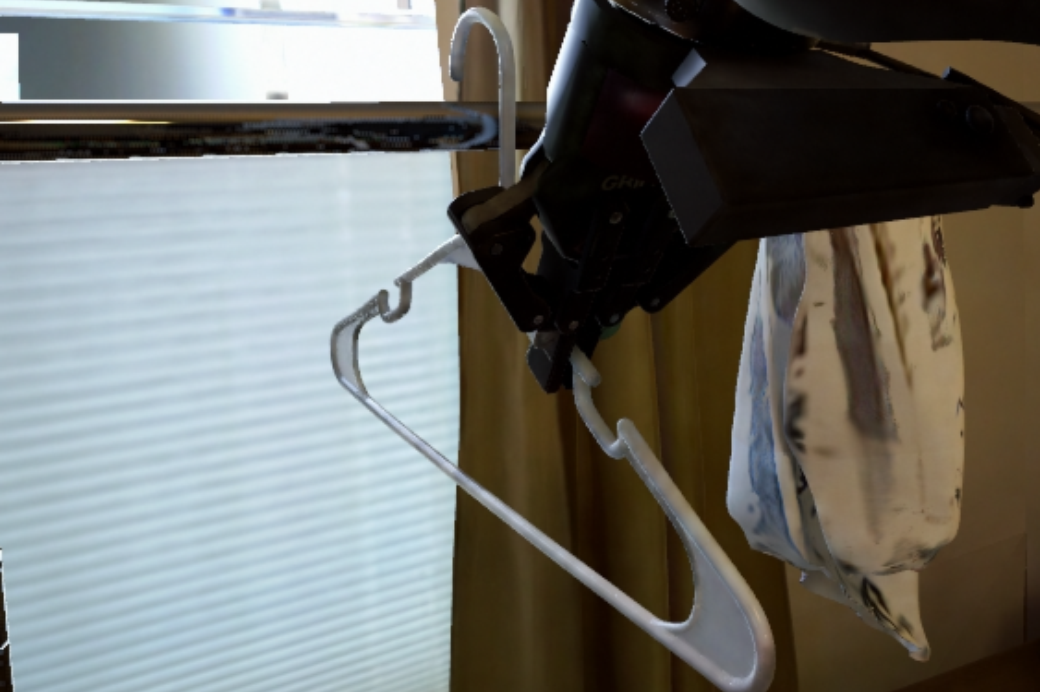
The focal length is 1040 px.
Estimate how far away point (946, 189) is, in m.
0.304
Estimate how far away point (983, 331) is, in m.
2.183
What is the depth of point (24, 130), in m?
0.369
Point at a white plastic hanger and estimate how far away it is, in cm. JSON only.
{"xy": [710, 635], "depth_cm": 37.0}
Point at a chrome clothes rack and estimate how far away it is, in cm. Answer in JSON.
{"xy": [475, 124], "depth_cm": 46.1}
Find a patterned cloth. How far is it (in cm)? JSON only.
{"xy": [817, 493], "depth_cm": 57.5}
